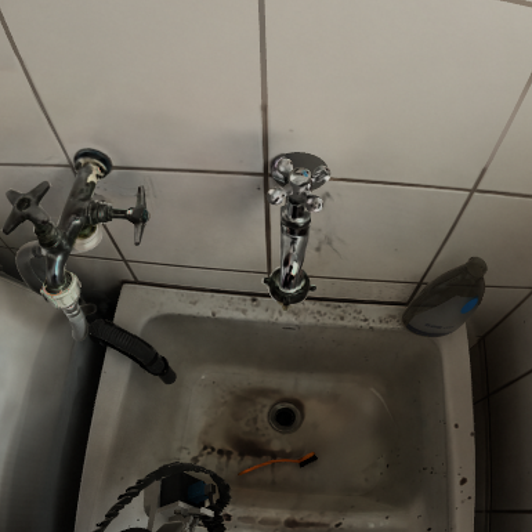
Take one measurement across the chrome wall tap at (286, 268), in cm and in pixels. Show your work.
Physical size ≈ 8.2 cm
Edge pixels: (282, 206), (290, 308)
Apparent size = √((290 - 282)² + (308 - 206)²) = 102 px
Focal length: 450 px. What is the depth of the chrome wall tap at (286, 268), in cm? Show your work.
Depth = focal length · physical size / apparent size = 450 · 8.2 / 102 = 36.2 cm
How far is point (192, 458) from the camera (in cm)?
77.4
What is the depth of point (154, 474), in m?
0.223
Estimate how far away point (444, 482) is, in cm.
50.8
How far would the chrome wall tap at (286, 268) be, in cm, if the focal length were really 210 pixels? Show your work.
Depth = focal length · physical size / apparent size = 210 · 8.2 / 102 = 16.9 cm
